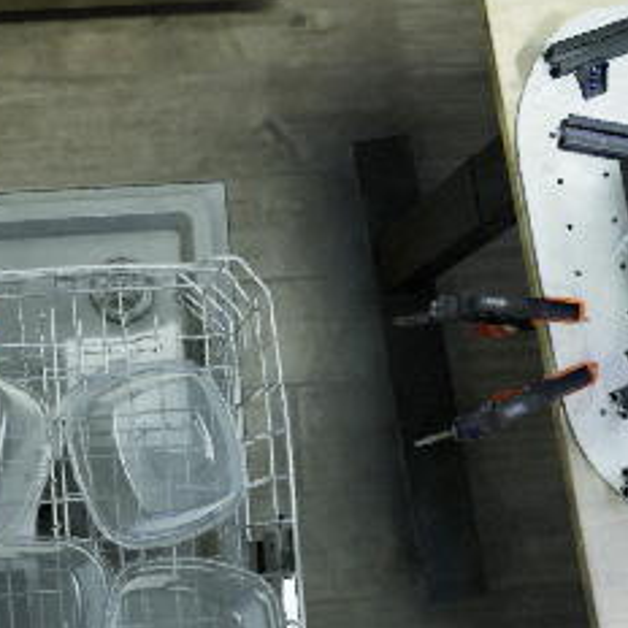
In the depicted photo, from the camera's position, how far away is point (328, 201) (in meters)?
1.985

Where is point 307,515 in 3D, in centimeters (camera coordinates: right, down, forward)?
(-0.9, 28.3, 190.5)

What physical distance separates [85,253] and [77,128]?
0.910ft

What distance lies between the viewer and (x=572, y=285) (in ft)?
3.893

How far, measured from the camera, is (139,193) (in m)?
1.748

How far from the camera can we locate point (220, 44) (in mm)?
1991

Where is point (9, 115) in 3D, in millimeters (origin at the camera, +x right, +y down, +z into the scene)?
(-428, -280, 1913)

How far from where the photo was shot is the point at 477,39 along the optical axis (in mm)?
2066

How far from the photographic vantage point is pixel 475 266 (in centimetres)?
201.0

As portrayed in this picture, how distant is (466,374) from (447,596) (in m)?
0.334

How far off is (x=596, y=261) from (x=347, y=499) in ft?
2.656

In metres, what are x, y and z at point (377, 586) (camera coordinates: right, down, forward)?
(0.090, 0.382, 1.908)

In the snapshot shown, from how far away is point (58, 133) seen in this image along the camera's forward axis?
1923 mm

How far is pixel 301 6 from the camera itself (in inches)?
79.68

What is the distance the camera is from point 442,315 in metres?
1.204

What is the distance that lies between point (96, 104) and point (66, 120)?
0.049 m
